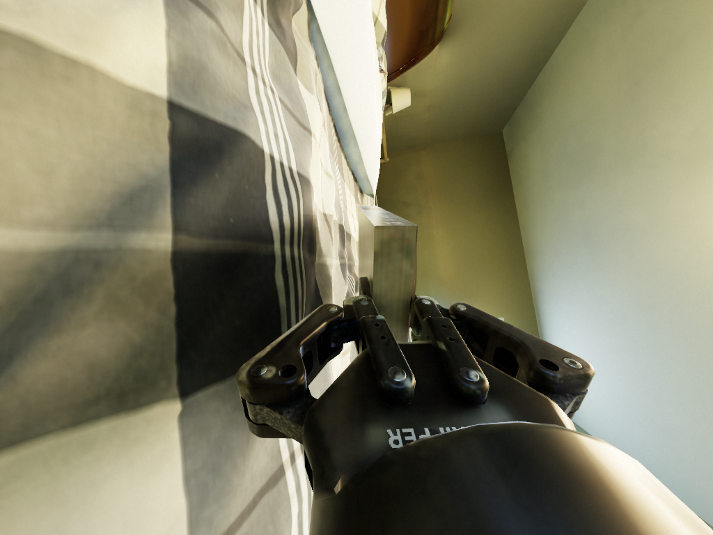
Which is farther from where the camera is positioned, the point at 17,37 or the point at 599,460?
the point at 17,37

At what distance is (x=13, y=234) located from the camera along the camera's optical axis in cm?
8.3

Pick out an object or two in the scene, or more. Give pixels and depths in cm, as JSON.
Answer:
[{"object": "white pillow", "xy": [345, 30], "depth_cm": 35.3}]

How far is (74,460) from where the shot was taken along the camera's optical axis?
82 millimetres

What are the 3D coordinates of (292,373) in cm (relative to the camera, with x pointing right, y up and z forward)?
(-2.3, -3.9, 7.9)

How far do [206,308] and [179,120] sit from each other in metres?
0.105

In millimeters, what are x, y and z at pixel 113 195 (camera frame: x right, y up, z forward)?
(-116, 34, 102)

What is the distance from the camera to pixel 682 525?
0.090 feet

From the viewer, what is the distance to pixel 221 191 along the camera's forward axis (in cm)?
13.3

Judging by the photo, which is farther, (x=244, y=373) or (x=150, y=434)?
(x=150, y=434)

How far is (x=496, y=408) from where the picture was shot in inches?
2.66

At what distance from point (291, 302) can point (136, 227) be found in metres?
0.094

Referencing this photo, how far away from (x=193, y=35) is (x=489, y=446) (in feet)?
0.721

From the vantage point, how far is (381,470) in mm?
37

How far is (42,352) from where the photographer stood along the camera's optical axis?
8.1 cm

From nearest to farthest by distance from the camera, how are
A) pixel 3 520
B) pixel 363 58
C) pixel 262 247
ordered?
pixel 3 520
pixel 262 247
pixel 363 58

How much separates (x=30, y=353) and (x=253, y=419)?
8.7 centimetres

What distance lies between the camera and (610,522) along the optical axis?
0.026m
